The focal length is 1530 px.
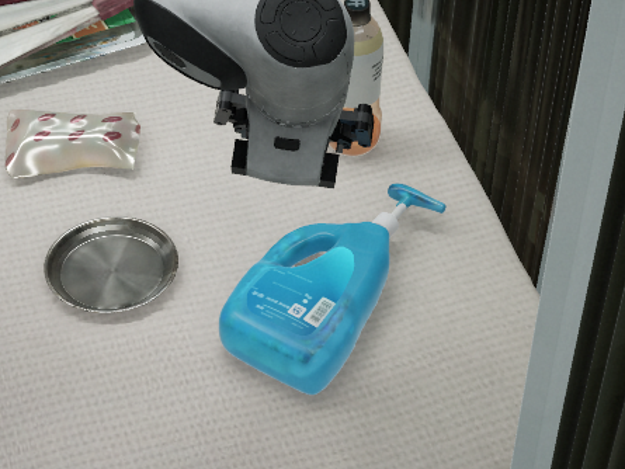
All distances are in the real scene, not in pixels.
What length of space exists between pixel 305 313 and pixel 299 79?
437mm

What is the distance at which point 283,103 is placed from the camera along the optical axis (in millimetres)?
1215

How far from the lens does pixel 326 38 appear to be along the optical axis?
1.15m

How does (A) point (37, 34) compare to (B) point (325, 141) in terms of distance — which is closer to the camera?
(B) point (325, 141)

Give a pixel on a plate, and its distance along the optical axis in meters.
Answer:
(103, 271), 1.669 meters

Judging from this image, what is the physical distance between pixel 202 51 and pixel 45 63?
0.73 m

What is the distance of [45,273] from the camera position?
1648 mm

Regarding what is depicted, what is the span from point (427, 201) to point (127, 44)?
459 millimetres

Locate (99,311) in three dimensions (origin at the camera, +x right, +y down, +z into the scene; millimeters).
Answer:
(-223, 80, 1612)

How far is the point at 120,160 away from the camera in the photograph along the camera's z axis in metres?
1.76

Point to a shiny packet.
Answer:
(56, 136)

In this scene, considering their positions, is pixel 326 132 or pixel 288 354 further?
pixel 288 354

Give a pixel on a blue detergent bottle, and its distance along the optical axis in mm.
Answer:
(278, 309), 1554 mm

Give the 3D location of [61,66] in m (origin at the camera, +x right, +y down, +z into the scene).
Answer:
(-0.306, -0.204, 1.876)

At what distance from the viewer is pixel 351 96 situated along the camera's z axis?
5.678ft

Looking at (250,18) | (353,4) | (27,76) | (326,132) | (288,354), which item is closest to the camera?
(250,18)

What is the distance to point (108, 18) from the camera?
1939 millimetres

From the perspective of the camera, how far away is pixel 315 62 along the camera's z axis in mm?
1151

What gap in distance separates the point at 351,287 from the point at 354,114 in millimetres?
256

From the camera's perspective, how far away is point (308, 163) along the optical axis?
50.43 inches
